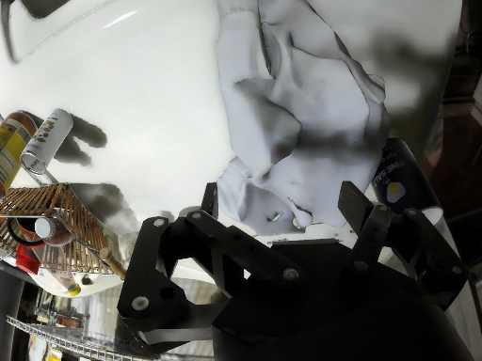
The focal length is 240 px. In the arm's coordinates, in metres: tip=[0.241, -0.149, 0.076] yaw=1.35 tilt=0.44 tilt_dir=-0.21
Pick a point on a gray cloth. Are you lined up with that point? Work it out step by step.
Gray cloth: pixel (289, 133)
Going straight down, the gripper lands at: (266, 115)
Gap right in the picture ≈ 0.021 m
Gap up in the picture ≈ -0.009 m
Picture right, in the arm's axes = (cos(yaw), sin(yaw)) = (cos(1.35), sin(1.35)) = (0.219, 0.976)
Picture up, in the arm's axes = (-sin(yaw), cos(yaw)) = (-0.976, 0.219)
Move = gap right × picture right + gap up × picture up = 0.021 × (0.219, 0.976) + (-0.009) × (-0.976, 0.219) = (0.013, 0.019) m
Target = tip + move = (0.241, -0.149) + (0.013, 0.019) = (0.254, -0.130) m
Distance to move = √(0.013² + 0.019²) = 0.023 m
Lined up (within 0.02 m)? 0.023 ≥ 0.02, so no
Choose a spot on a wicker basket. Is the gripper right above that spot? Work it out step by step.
Wicker basket: pixel (107, 257)
Going straight down, the gripper lands at: (266, 115)
Gap right in the picture ≈ -0.230 m
Gap up in the picture ≈ -0.191 m
Picture right, in the arm's axes = (cos(yaw), sin(yaw)) = (cos(1.35), sin(1.35)) = (0.219, 0.976)
Picture up, in the arm's axes = (-sin(yaw), cos(yaw)) = (-0.976, 0.219)
Move = gap right × picture right + gap up × picture up = -0.230 × (0.219, 0.976) + (-0.191) × (-0.976, 0.219) = (0.136, -0.266) m
Target = tip + move = (0.241, -0.149) + (0.136, -0.266) = (0.377, -0.415) m
Distance to move = √(0.136² + (-0.266)²) = 0.299 m
Lined up (within 0.02 m)? 0.299 ≥ 0.02, so no
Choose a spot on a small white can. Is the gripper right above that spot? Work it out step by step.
Small white can: pixel (41, 142)
Going straight down, the gripper lands at: (266, 115)
Gap right in the picture ≈ -0.267 m
Gap up in the picture ≈ -0.010 m
Picture right, in the arm's axes = (cos(yaw), sin(yaw)) = (cos(1.35), sin(1.35)) = (0.219, 0.976)
Picture up, in the arm's axes = (-sin(yaw), cos(yaw)) = (-0.976, 0.219)
Move = gap right × picture right + gap up × picture up = -0.267 × (0.219, 0.976) + (-0.010) × (-0.976, 0.219) = (-0.049, -0.263) m
Target = tip + move = (0.241, -0.149) + (-0.049, -0.263) = (0.192, -0.412) m
Distance to move = √((-0.049)² + (-0.263)²) = 0.268 m
Lined up (within 0.02 m)? 0.268 ≥ 0.02, so no
